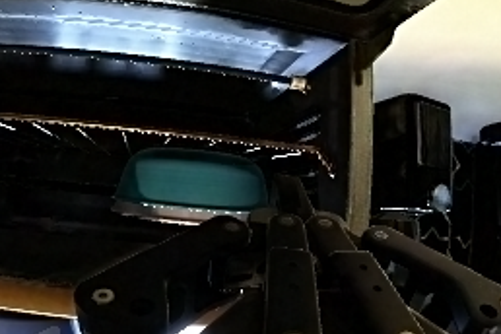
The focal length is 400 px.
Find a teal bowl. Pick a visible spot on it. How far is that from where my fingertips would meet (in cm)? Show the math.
Where the fingertips would meet: at (282, 195), depth ≈ 17.3 cm
Teal bowl: at (200, 185), depth ≈ 23.9 cm
Ahead = object depth - fingertip depth = 23.9 - 17.3 = 6.6 cm
Right of the fingertips ≈ -3.9 cm
Down from the fingertips ≈ -0.3 cm
Distance = √(ahead² + right² + down²) = √(6.6² + (-3.9)² + (-0.3)²) = 7.7 cm
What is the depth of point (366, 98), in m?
0.239
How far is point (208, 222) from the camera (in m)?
0.122
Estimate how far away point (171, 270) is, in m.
0.100
